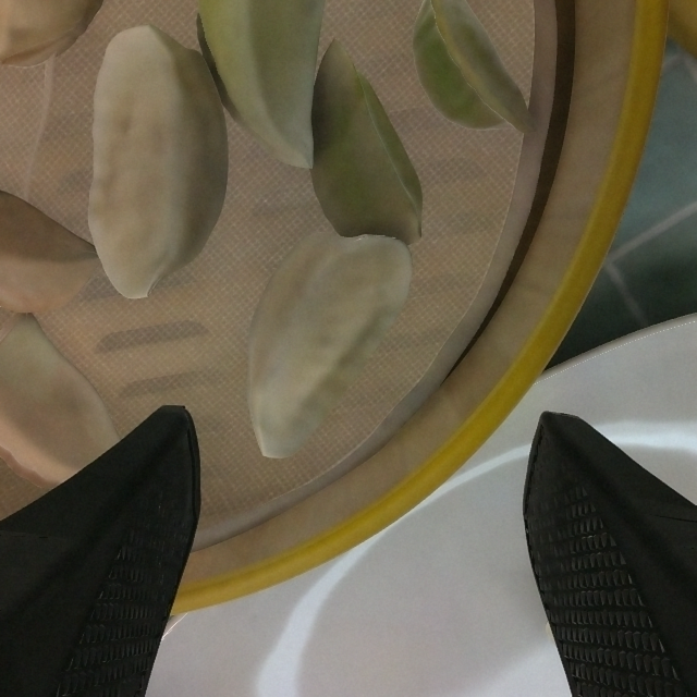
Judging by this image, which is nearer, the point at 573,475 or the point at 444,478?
the point at 573,475

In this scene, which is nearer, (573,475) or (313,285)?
(573,475)

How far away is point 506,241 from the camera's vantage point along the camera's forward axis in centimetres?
18.0

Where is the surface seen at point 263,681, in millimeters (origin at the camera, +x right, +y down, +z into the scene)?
(-27, 107, 225)

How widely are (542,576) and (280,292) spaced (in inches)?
3.32

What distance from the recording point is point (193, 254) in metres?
0.17

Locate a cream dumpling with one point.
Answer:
[347,289]

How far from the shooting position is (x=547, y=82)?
172 mm

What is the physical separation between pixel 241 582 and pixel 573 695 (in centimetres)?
7.6

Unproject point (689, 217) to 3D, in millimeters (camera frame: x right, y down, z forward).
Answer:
(101, -39, 207)

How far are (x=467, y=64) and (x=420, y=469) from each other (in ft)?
0.29

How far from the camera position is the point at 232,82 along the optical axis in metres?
0.15

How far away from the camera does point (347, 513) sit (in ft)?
0.52

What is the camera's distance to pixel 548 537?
0.11m

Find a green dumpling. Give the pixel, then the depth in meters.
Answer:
(469, 94), 0.158 meters

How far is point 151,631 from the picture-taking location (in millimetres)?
97

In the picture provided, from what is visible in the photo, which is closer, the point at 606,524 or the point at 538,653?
the point at 606,524

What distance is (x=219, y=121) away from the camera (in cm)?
16.8

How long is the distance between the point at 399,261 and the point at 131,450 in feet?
0.27
